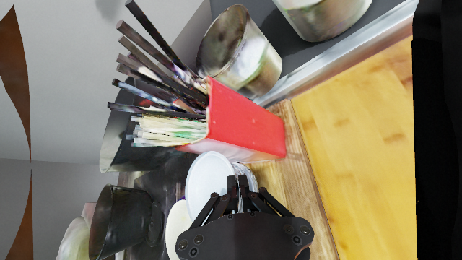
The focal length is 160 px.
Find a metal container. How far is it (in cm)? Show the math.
Position in the image: (228, 42)
Edge pixels: (205, 33), (282, 67)
Apparent size = √((282 − 205)² + (67 − 33)²) = 84 px
True size ≈ 15.6 cm
Depth = focal length × true size / apparent size = 160 × 15.6 / 84 = 29.7 cm
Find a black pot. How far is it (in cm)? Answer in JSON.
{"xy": [114, 228], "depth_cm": 41.5}
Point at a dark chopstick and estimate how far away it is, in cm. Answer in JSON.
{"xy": [133, 5], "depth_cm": 10.1}
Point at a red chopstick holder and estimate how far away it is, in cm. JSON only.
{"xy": [258, 134], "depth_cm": 22.4}
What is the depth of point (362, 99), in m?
0.232
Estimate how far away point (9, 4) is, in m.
0.659
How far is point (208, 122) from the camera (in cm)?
16.1
